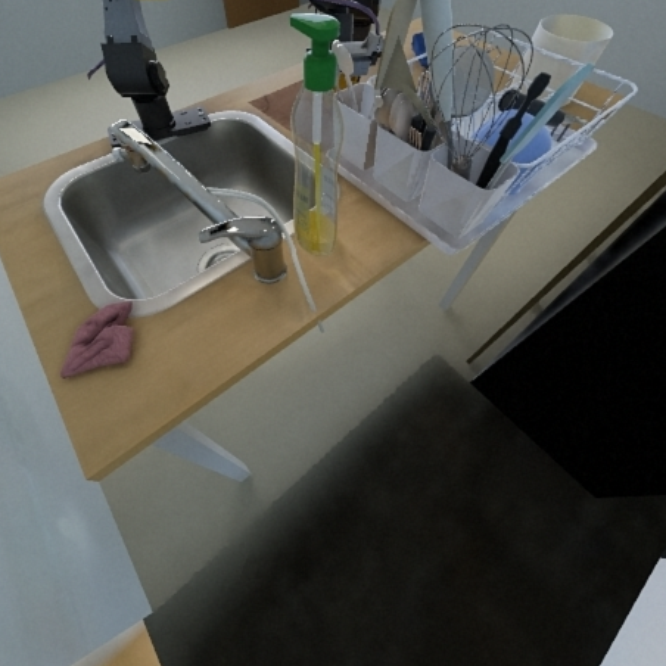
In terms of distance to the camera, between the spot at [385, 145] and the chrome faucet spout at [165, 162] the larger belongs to the spot at [385, 145].
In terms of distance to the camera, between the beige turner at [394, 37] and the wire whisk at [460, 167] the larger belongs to the wire whisk.
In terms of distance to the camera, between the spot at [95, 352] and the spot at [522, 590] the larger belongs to the spot at [522, 590].
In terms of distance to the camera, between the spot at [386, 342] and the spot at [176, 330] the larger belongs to the spot at [386, 342].
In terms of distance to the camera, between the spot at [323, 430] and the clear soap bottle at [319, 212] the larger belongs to the spot at [323, 430].
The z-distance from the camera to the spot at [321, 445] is 125.3 cm.
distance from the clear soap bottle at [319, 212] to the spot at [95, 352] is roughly 33.1 cm
